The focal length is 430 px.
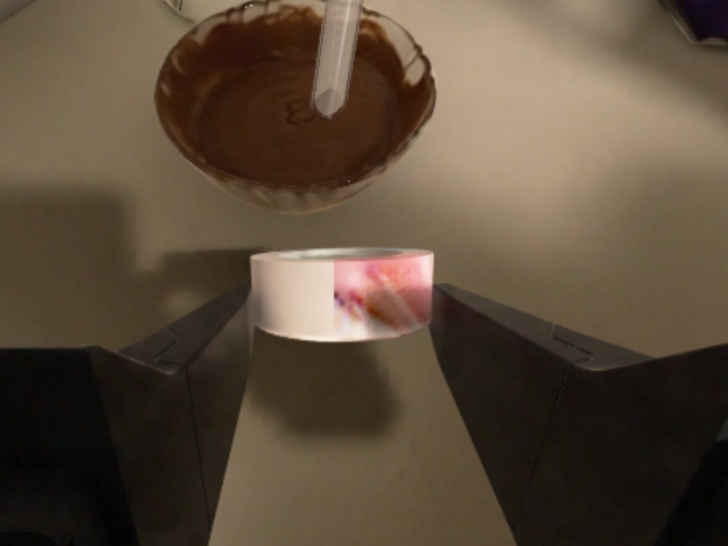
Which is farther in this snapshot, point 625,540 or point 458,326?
point 458,326

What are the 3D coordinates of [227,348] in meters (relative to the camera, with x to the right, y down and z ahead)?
(-0.028, 0.015, 0.079)

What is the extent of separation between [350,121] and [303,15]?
6.0 centimetres

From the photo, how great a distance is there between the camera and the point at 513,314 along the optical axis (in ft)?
0.30

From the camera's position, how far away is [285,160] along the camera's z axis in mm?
197

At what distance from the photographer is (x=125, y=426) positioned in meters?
0.04

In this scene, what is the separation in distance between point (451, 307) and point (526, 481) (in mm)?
37

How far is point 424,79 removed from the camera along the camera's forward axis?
20.0 cm

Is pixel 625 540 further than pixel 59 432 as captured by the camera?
Yes

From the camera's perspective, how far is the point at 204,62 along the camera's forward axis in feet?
0.68

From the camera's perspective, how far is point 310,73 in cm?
22.7

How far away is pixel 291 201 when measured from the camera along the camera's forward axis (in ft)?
0.56

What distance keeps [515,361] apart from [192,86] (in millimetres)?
193

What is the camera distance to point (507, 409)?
82mm

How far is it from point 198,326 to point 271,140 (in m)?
0.15

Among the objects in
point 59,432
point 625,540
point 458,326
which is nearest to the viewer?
point 59,432

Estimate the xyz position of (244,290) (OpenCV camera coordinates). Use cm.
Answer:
(-3.0, 0.4, 10.0)
